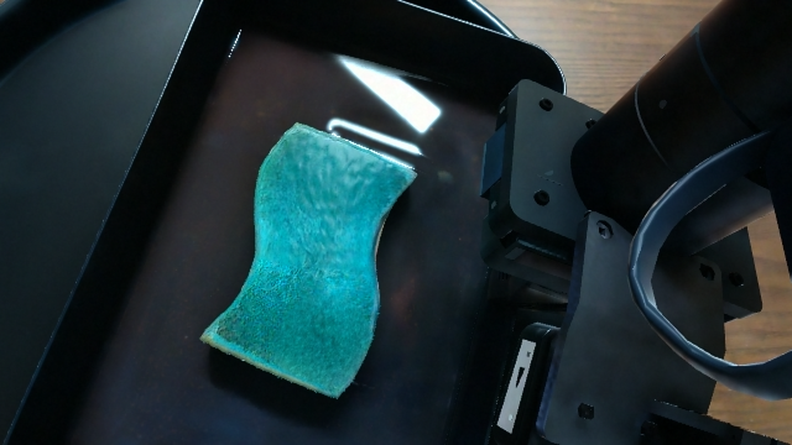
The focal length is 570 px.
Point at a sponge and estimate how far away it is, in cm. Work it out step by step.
Location: (303, 261)
Opposite edges: (274, 374), (354, 144)
Size in the image = √((354 − 274)² + (374 − 144)²) = 244 px
Actual size ≈ 11.4 cm
Depth = focal length × actual size ÷ size in the image = 570 × 11.4 ÷ 244 = 26.6 cm
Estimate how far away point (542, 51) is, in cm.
29.2
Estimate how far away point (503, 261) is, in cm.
19.1
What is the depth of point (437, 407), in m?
0.280
